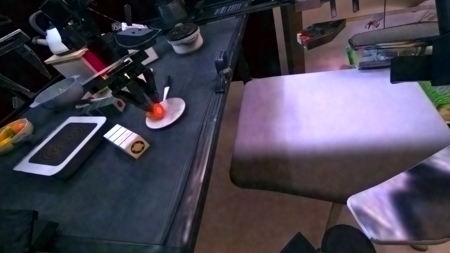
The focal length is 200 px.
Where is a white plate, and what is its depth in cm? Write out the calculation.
Position in the image: (170, 106)
Edges: (150, 128), (181, 98)
Span in pixels = √((181 − 150)² + (128 − 98)²) = 43 px
Actual span ≈ 9.9 cm
Depth = focal length × actual span ÷ span in pixels = 200 × 9.9 ÷ 43 = 46.0 cm
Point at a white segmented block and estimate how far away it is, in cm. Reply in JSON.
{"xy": [137, 143], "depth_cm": 39.4}
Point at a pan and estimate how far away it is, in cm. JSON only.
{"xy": [27, 136], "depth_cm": 48.5}
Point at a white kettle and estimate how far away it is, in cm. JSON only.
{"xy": [54, 42], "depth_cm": 61.3}
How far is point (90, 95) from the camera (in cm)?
63.6
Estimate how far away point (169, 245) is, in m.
0.273
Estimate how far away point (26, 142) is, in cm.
54.6
